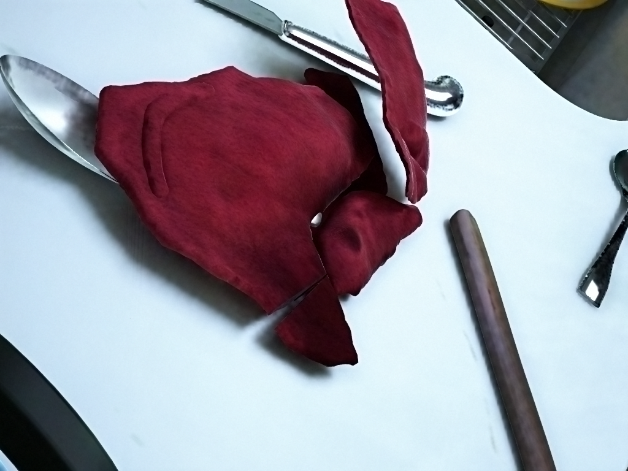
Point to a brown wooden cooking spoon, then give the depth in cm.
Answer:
(511, 385), 106.5 cm

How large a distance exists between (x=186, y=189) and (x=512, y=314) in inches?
8.85

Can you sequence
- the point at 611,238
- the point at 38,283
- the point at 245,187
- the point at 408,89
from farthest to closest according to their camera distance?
the point at 611,238
the point at 408,89
the point at 245,187
the point at 38,283

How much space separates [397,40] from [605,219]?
0.627 feet

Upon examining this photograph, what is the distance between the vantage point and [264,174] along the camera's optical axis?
101.0cm

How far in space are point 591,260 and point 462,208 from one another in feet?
0.304

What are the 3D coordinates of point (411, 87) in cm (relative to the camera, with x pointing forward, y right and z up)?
(110.9, 5.1, 7.7)

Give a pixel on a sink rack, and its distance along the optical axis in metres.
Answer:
[487, 20], 1.751 metres

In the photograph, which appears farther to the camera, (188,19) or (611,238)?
(611,238)

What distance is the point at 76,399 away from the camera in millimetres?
892

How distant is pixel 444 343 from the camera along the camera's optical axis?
3.507ft

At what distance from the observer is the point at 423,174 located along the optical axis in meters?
1.089

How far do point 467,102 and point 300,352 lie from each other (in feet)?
0.946

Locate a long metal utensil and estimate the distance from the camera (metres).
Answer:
(329, 52), 1.151 metres

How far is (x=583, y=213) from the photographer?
4.015ft

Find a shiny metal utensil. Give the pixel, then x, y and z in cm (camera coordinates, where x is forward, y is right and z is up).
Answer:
(593, 294), at (117.0, 15.3, -3.2)

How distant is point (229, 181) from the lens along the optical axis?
0.994 meters

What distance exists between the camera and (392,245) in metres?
1.074

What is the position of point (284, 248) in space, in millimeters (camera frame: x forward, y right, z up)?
(1004, -14, -6)

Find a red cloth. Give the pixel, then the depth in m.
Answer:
(201, 154), 0.991 m

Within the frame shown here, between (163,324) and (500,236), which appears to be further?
(500,236)

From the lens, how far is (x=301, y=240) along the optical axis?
3.329 feet
